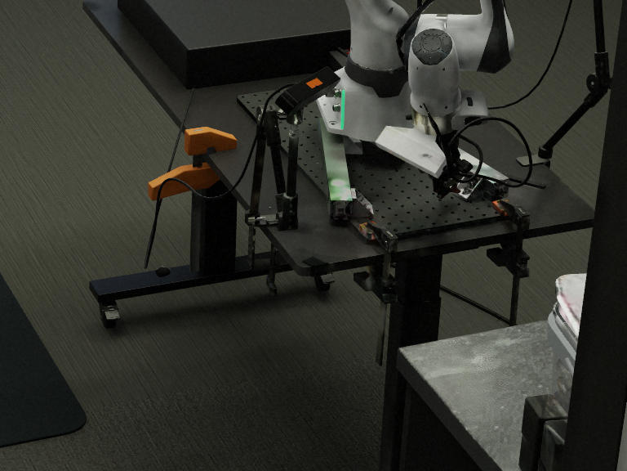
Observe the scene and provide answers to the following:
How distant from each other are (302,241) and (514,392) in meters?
0.698

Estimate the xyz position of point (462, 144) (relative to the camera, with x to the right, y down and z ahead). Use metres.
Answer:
(0.287, -0.175, 4.140)

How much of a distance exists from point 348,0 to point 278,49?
1.535 ft

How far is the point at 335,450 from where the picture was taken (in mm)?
4551

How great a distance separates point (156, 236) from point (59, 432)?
2.918 feet

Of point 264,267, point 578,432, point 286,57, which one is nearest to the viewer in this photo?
point 578,432

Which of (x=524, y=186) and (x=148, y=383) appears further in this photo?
(x=148, y=383)

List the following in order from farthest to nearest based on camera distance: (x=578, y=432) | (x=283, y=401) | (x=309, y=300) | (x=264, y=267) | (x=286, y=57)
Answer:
(x=309, y=300)
(x=283, y=401)
(x=286, y=57)
(x=264, y=267)
(x=578, y=432)

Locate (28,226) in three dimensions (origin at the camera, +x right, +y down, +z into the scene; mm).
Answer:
(-706, -23, 5329)

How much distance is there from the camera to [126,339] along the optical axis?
489.1 centimetres

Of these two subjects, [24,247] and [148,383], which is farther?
[24,247]

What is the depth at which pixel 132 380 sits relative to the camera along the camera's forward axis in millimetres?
4744

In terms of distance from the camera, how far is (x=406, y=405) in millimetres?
3323

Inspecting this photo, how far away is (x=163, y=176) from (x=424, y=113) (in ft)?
2.031

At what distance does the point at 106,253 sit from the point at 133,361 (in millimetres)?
495

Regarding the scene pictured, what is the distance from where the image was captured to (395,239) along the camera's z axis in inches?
145.98

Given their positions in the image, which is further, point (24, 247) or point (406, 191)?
point (24, 247)

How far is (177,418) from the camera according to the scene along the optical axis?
4.625 meters

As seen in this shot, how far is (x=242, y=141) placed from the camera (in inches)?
161.40

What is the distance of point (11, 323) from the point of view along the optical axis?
491.1 cm

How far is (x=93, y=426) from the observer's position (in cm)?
458.1

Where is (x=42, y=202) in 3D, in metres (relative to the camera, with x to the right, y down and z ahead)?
(-0.685, -0.084, 5.440)

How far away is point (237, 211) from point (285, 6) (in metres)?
1.087
